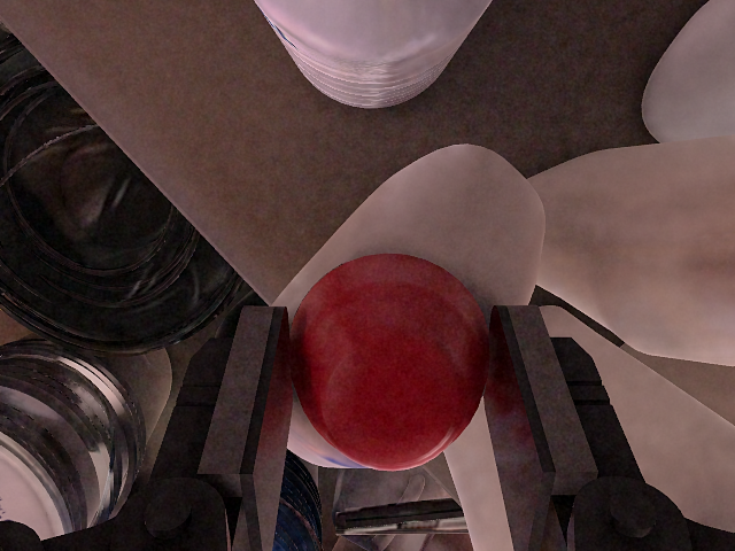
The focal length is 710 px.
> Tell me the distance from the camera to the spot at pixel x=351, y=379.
96 millimeters
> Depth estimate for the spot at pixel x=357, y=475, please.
1062 millimeters
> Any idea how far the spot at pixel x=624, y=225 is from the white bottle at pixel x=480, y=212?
58 millimeters
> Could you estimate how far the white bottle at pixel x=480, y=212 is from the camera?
135 millimeters
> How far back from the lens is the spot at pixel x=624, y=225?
175 millimeters
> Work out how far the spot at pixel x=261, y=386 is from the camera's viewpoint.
97 millimeters
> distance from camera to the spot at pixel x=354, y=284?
110 millimeters
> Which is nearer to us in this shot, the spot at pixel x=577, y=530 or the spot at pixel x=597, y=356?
the spot at pixel x=577, y=530
